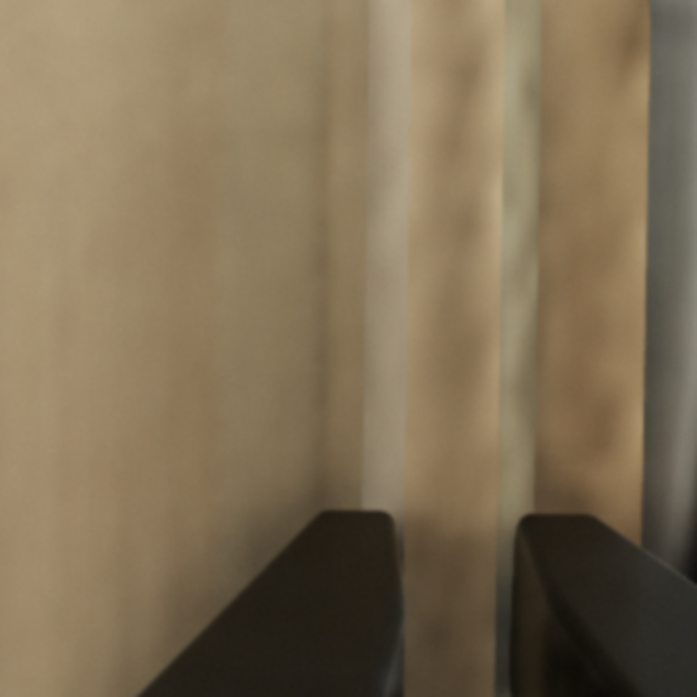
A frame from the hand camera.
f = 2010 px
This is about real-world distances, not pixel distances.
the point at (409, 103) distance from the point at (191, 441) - 2 centimetres
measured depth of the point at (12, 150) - 11 centimetres
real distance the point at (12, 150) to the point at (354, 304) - 2 centimetres
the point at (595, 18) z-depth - 11 centimetres
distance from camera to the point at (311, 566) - 10 centimetres
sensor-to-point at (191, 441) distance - 11 centimetres
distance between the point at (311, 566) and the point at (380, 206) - 2 centimetres
